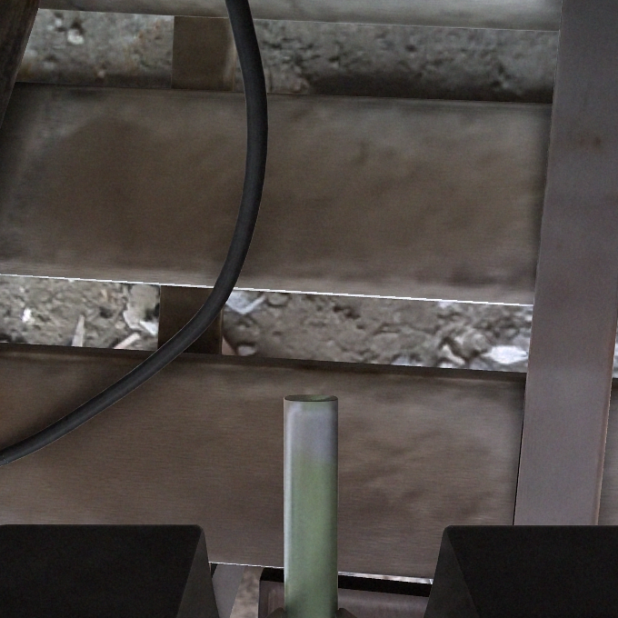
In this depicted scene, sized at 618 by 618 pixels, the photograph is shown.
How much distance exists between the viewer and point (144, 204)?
0.21 metres

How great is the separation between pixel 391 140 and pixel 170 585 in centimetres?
18.4

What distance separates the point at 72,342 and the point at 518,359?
82.6 centimetres

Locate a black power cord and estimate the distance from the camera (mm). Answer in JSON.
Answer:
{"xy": [69, 423], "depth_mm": 207}

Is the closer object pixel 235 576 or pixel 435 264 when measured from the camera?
pixel 435 264

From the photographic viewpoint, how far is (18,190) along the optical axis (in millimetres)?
211

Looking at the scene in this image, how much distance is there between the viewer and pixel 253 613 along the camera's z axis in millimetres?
1158

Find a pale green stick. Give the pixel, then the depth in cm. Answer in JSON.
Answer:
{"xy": [315, 444], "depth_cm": 13.9}

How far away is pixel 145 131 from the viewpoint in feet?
0.69

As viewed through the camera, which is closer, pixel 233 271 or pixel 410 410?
pixel 233 271

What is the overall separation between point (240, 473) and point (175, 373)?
4.2 centimetres

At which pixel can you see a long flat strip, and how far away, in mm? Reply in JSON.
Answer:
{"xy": [594, 155], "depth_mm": 196}

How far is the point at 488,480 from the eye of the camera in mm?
213

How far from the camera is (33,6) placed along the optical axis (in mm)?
198

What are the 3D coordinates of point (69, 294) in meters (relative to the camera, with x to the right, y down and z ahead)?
(-0.449, -0.027, 1.132)

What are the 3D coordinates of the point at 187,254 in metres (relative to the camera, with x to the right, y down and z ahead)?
(-0.042, -0.019, 0.208)

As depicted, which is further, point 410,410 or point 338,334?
point 338,334

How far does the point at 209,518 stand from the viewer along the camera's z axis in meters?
0.22

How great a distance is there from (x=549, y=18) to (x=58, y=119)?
178 millimetres

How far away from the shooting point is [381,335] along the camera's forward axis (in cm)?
112.0
